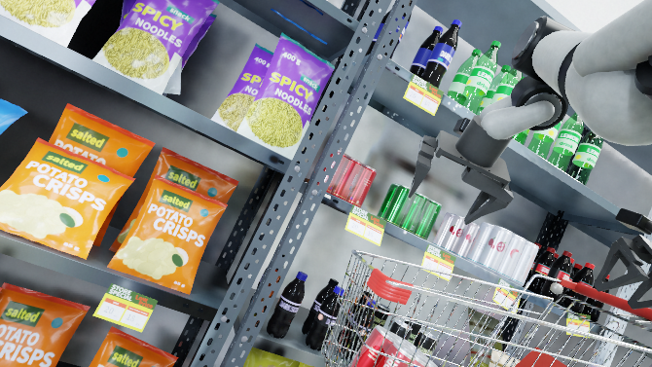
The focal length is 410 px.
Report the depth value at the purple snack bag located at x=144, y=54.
From where the picture was taken, the purple snack bag located at x=144, y=54 is about 0.974 m away.
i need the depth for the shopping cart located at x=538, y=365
In camera coordinates, the shopping cart located at x=538, y=365 has a depth of 1.004 m.
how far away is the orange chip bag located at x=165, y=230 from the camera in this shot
The orange chip bag located at x=165, y=230 has a depth from the camera of 0.967 m.
